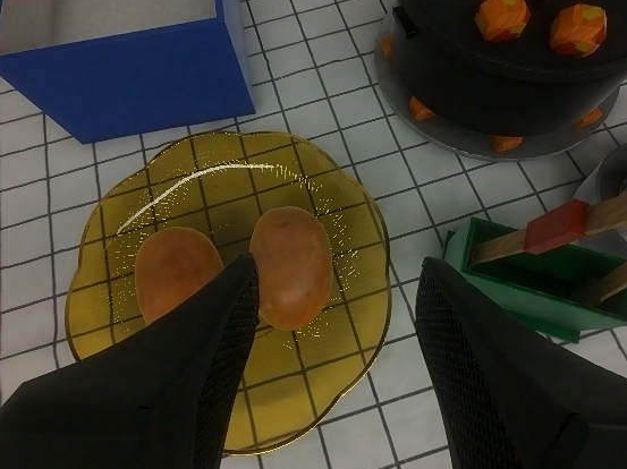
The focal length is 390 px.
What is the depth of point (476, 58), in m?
0.271
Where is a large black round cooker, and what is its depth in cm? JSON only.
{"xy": [517, 112], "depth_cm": 30.7}
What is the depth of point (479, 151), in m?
0.352
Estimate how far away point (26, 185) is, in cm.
37.3
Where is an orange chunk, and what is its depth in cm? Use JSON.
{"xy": [501, 17], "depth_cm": 26.0}
